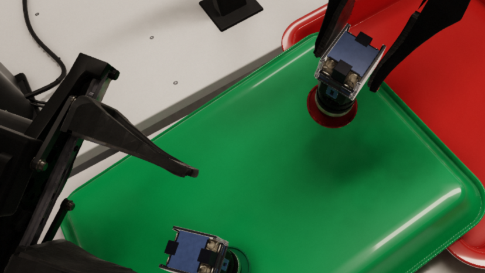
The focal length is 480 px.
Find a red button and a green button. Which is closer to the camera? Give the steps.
Red button: pixel (334, 79), depth ≈ 28.6 cm
Green button: pixel (229, 264), depth ≈ 34.1 cm
Compare the depths: 28.6 < 34.1
Answer: red button
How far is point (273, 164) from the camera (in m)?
0.410
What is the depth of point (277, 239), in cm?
37.9
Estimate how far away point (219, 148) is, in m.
0.427
